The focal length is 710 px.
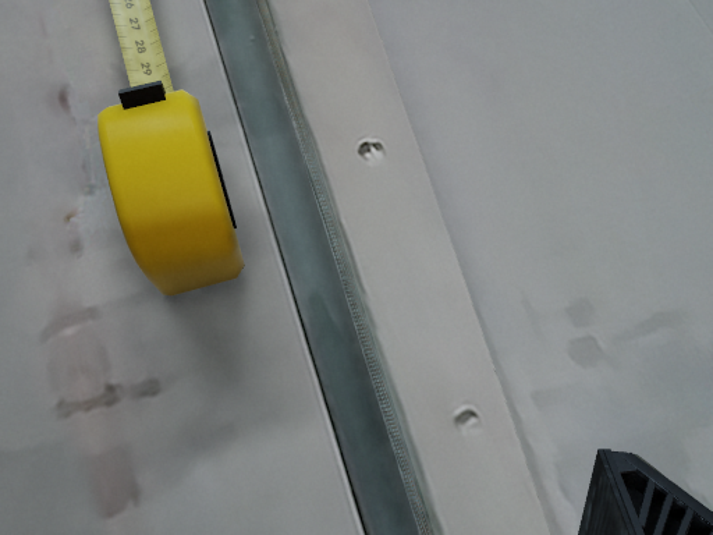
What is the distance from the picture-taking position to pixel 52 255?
0.851ft

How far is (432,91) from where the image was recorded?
0.306 meters

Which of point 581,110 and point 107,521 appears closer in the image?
point 107,521

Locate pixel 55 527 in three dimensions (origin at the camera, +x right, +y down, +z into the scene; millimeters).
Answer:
(-101, 87, 238)

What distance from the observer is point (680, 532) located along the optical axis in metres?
0.088

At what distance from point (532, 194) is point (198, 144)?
0.483ft

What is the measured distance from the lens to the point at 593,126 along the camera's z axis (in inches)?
12.10

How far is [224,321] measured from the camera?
0.258 m

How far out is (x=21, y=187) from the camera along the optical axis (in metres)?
0.265

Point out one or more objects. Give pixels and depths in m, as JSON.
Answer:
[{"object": "yellow tape measure", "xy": [178, 197], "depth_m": 0.211}]

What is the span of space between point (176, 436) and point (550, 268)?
0.160 metres

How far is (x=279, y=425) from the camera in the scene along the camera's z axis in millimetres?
251

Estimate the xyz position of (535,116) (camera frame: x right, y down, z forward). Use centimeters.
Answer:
(7.7, -6.5, 30.6)

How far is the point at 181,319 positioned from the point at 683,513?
0.197m

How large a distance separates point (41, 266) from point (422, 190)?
14.1 cm

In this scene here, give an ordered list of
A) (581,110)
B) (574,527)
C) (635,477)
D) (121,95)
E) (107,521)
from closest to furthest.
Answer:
(635,477) < (121,95) < (107,521) < (574,527) < (581,110)

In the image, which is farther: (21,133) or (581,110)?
(581,110)

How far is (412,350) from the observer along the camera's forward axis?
24.1 centimetres
